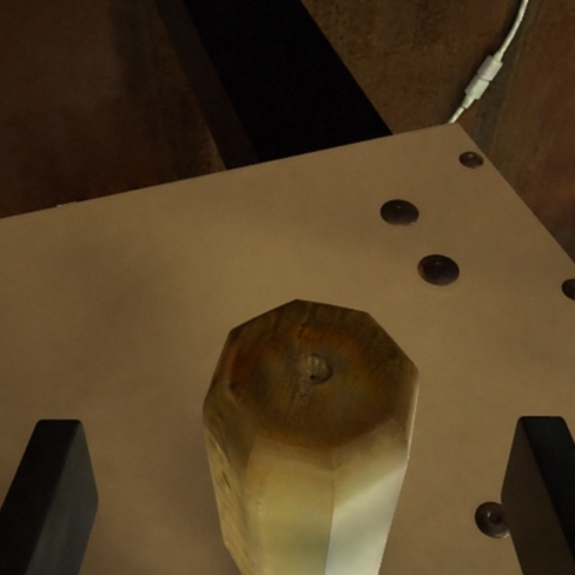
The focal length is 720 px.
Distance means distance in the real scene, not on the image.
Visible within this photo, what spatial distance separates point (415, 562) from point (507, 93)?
3.585ft

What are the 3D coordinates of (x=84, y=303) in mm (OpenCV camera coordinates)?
(-98, 8, 350)

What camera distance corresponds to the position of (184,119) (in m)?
1.044

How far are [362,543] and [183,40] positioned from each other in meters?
0.613

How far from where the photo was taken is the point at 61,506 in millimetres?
109

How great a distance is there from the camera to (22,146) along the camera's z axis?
0.991 m

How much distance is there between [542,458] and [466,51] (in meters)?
1.113

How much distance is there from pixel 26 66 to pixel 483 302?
0.759 metres

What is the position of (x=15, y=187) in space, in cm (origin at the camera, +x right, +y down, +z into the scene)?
(-39.0, -14.3, 103.6)

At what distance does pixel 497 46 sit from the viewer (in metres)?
1.135

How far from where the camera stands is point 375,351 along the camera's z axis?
4.64 inches

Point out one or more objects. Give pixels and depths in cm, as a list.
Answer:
- white cable (476, 85): 115.5 cm

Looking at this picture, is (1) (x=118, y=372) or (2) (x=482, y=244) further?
(2) (x=482, y=244)

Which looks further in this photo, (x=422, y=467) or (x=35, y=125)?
(x=35, y=125)

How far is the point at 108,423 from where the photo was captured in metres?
0.306

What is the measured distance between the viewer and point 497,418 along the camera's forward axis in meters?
0.308

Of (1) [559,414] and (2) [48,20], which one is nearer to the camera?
(1) [559,414]

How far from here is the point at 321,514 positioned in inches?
4.48
